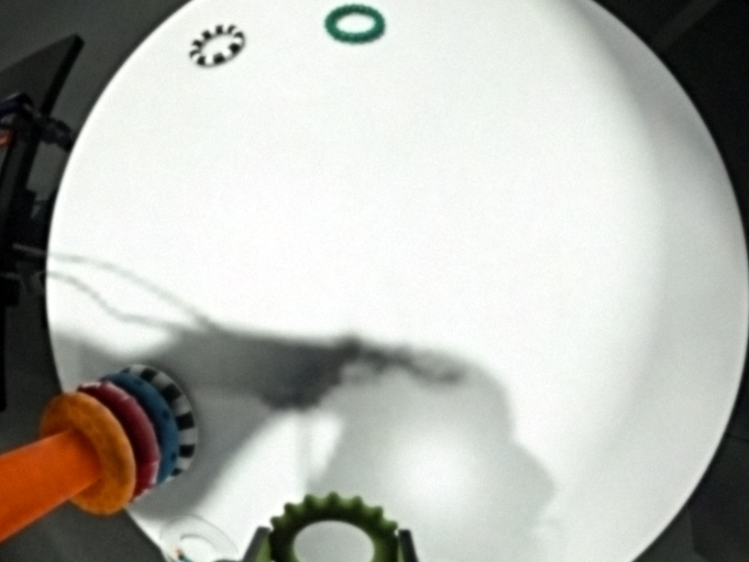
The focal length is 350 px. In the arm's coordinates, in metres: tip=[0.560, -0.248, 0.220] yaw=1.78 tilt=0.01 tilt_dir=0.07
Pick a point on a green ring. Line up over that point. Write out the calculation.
Green ring: at (377, 19)
Where the gripper would land: (342, 452)
Gap right in the picture ~ 0.033 m
Gap up in the picture ~ 0.411 m
Picture right, in the arm's axes = (cos(yaw), sin(yaw)) = (cos(1.78), sin(1.78)) = (-0.208, 0.978)
Picture up, in the arm's axes = (-sin(yaw), cos(yaw)) = (-0.978, -0.208)
Move = gap right * picture right + gap up * picture up = 0.033 * (-0.208, 0.978) + 0.411 * (-0.978, -0.208) = (-0.409, -0.053) m
Goal = tip + move = (0.560, -0.248) + (-0.409, -0.053) = (0.151, -0.301) m
Length of the move = sqrt((-0.409)**2 + (-0.053)**2) = 0.412 m
Already lined up (within 0.02 m)? 0.412 >= 0.02, so no
